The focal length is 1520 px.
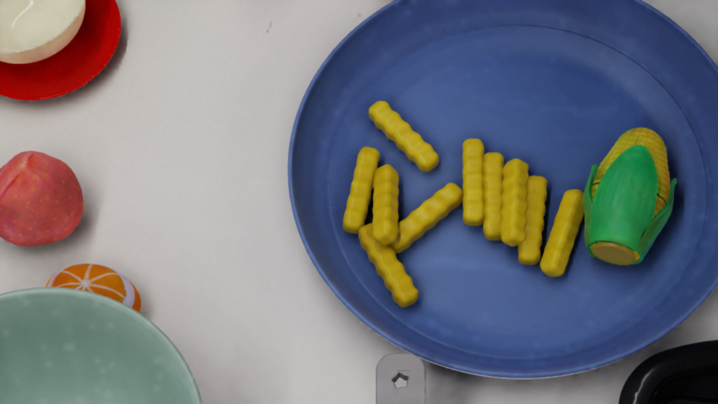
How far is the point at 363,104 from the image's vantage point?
874mm

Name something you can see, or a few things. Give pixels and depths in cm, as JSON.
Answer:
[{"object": "pinkish red toy fruit", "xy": [36, 215], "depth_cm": 81.9}, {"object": "corn cob toy", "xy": [640, 191], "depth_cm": 79.6}]

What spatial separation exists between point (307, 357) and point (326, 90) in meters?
0.15

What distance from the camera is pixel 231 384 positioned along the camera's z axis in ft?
2.66

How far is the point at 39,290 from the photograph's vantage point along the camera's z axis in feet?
2.45

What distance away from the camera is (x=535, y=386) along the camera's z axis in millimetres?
800

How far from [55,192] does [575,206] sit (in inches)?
11.10

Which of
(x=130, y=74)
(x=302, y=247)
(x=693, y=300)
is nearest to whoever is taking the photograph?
(x=693, y=300)

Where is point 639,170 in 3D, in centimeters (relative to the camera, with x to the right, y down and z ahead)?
(14.8, -1.7, 79.9)

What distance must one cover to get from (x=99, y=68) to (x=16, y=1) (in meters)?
0.07

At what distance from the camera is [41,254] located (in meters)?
0.85

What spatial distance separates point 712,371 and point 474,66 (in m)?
0.23

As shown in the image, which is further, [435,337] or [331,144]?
[331,144]

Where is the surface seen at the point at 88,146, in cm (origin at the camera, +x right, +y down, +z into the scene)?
(-15.8, -3.2, 88.4)

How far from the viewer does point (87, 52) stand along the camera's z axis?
91.1 centimetres

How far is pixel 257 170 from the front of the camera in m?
0.87

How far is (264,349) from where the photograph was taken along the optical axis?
819 mm
